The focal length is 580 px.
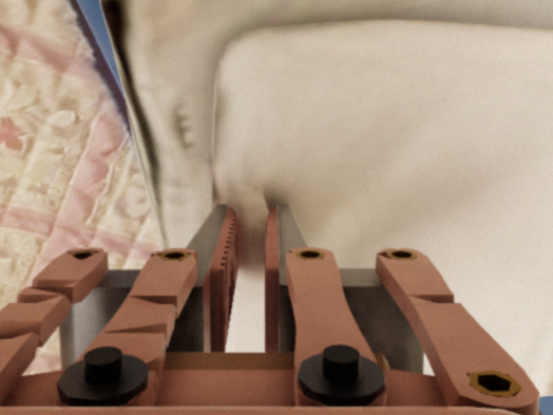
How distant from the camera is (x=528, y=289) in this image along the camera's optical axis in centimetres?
22.0

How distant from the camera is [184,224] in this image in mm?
236

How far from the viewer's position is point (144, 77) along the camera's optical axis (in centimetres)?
18.5

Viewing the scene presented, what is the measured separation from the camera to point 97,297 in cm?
11.5

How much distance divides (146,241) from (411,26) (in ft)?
1.01

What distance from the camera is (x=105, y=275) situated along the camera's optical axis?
11.8 cm

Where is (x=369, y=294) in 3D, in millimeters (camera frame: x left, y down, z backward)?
(-18, 16, -116)

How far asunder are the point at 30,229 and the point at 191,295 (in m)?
0.33

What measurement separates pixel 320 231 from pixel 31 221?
0.916ft

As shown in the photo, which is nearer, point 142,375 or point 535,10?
point 142,375

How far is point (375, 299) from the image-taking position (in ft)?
0.38

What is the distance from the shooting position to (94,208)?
1.367 feet

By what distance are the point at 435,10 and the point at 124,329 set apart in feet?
0.52

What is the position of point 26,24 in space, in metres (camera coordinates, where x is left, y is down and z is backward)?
(0.146, -0.107, -0.329)

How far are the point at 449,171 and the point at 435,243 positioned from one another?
2.8 centimetres

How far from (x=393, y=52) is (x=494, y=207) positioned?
0.223 feet

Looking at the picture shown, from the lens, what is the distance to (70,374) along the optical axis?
7.2cm

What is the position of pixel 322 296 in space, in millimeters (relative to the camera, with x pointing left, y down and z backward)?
(-8, 14, -98)

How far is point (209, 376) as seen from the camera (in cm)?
8.3
